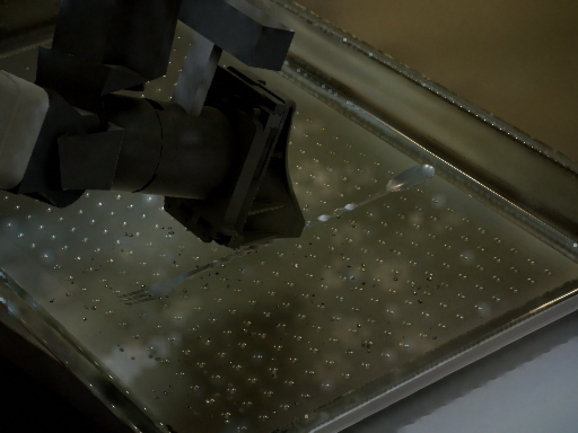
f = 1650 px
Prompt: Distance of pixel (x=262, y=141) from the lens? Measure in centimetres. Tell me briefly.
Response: About 98.9 centimeters.

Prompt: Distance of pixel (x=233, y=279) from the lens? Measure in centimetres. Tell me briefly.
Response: About 109.3 centimeters.

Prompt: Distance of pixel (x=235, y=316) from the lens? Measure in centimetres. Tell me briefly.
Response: About 105.8 centimeters.

